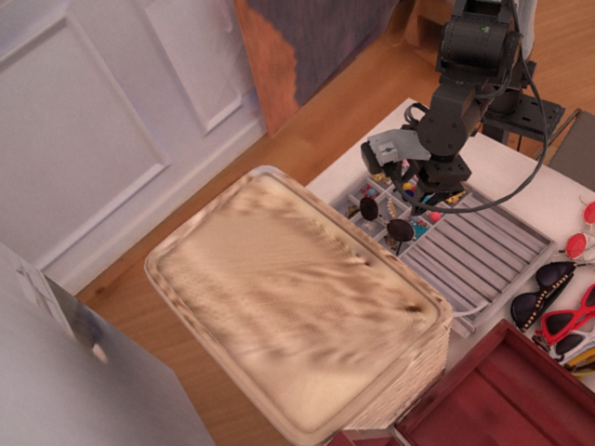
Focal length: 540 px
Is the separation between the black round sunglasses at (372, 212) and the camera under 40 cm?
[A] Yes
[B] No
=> [B]
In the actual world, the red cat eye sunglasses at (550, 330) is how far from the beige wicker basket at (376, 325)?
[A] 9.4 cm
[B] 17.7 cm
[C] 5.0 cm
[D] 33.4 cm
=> [D]
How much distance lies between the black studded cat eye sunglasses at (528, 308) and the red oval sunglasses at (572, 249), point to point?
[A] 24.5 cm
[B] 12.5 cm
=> [B]
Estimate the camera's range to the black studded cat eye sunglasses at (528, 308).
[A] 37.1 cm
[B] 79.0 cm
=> [B]
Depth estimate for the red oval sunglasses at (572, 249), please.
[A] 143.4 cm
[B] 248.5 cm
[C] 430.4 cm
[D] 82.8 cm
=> [D]
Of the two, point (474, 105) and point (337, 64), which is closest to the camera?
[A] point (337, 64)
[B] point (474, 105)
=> [B]
